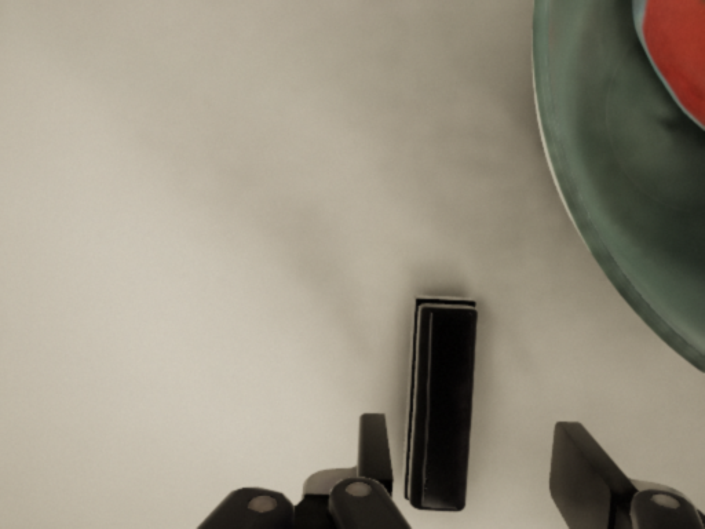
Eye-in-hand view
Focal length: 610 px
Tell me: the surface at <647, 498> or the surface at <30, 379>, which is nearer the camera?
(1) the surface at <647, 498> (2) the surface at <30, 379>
1
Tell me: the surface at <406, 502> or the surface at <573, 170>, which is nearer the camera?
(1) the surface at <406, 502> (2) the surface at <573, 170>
2
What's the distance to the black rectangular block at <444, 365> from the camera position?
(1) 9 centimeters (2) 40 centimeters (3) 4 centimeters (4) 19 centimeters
4
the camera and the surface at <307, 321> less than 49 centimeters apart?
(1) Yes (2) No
1
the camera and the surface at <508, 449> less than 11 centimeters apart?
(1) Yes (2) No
2
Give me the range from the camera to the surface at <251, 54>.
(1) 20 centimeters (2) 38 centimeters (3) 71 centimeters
1
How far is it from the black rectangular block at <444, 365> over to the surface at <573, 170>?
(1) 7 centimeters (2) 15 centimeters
1
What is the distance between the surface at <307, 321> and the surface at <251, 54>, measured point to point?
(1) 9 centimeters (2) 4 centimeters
1
